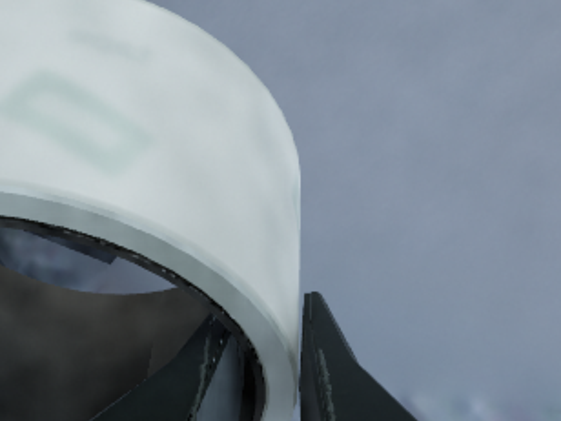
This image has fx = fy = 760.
Judging by eye, the point at (259,115) is 14.0 centimetres from the camera.
In this image, the depth of the point at (201,370) is roughly 10.1 centimetres.
Seen from the camera, the point at (248,126) lies at a depth of 13.4 centimetres.
